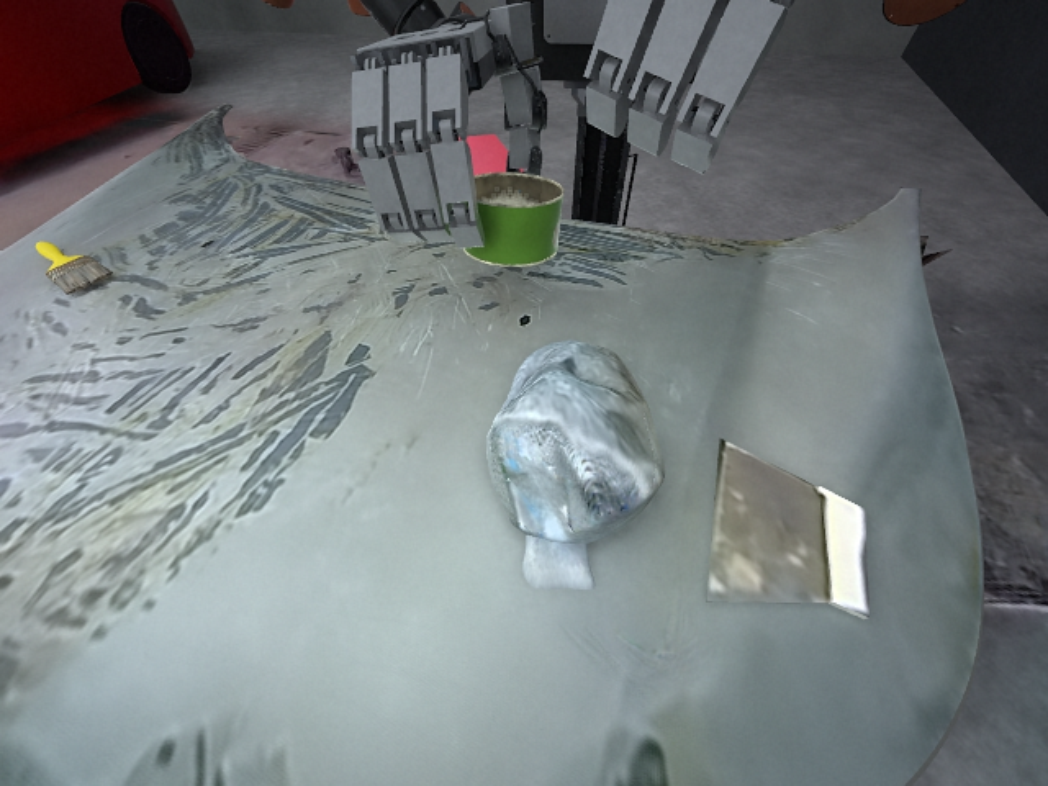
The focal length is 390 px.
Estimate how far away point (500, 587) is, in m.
0.284
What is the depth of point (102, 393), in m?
0.392
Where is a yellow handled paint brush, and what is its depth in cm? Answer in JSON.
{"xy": [77, 269], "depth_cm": 52.1}
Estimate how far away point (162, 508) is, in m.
0.317
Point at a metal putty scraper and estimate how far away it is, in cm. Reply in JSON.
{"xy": [763, 511], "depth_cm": 31.7}
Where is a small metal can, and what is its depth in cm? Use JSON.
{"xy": [521, 225], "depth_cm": 35.1}
